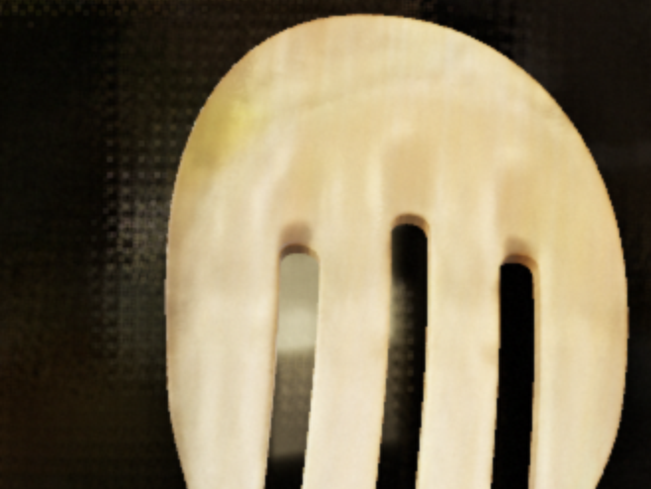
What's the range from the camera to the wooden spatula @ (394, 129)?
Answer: 16.6 cm
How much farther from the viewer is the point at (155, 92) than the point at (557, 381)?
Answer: 2.9 cm
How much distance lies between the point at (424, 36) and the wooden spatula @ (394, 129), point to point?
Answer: 1.4 cm
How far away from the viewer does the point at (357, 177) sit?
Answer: 16.6 cm
